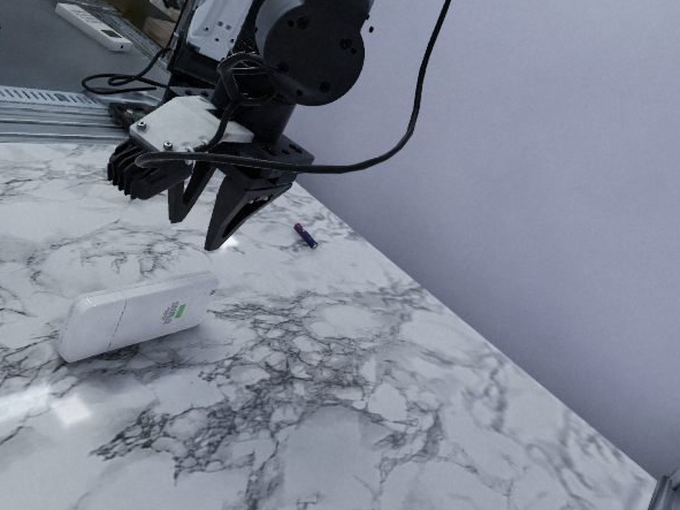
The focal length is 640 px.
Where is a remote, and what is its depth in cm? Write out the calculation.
Pixel: (91, 23)
Edge pixels: (58, 3), (128, 51)
Size in the image = √((128 − 58)² + (51 − 3)²) = 85 px
Actual size ≈ 14.0 cm
Distance = focal length × actual size ÷ size in the image = 640 × 14.0 ÷ 85 = 105.4 cm
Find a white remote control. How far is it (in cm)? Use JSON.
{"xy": [191, 302], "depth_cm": 53.2}
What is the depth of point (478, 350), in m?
0.786
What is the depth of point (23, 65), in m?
0.857
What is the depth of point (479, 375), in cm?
73.5
